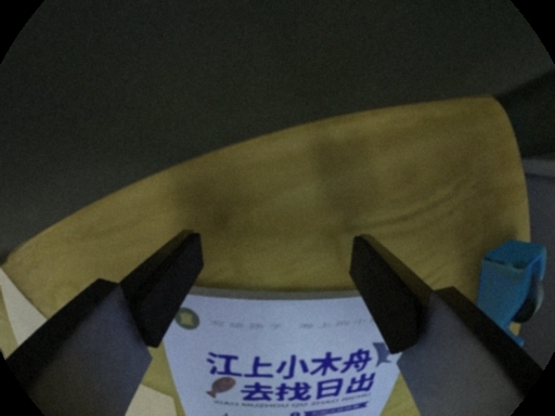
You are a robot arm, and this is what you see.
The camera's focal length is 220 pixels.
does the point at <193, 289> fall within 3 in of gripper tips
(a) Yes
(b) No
(a)
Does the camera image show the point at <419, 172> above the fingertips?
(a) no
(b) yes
(b)
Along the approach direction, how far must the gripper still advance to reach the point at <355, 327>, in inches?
0.2 in
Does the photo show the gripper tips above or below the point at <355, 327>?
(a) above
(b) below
(a)
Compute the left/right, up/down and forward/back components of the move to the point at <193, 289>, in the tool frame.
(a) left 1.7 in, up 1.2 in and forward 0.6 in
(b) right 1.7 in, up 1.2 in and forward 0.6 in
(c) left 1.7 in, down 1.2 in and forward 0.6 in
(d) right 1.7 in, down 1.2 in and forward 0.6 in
(c)
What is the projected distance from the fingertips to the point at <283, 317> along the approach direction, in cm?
0.7 cm
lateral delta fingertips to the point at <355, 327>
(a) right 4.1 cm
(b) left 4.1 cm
(a)
